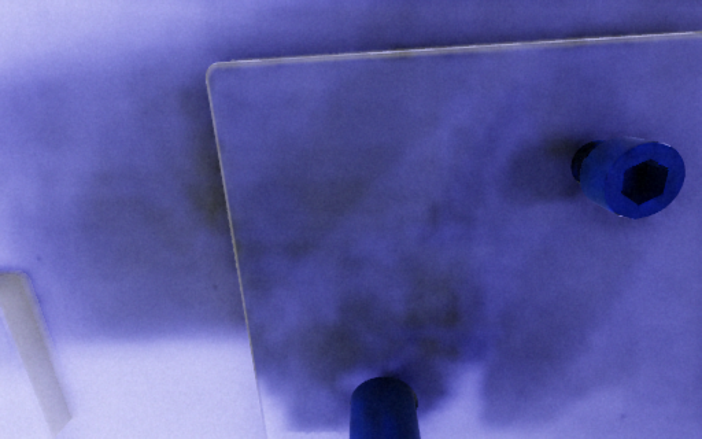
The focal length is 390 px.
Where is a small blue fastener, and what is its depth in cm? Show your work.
Position in the image: (658, 169)
Edges: (619, 215), (634, 137)
Size in the image = sqrt((634 - 619)^2 + (215 - 137)^2) = 79 px
Real size: about 1.3 cm
Distance = focal length * real size / size in the image = 390 * 1.3 / 79 = 6.4 cm
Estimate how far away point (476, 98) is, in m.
0.07
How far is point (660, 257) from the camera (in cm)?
8.3
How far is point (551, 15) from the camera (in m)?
0.08
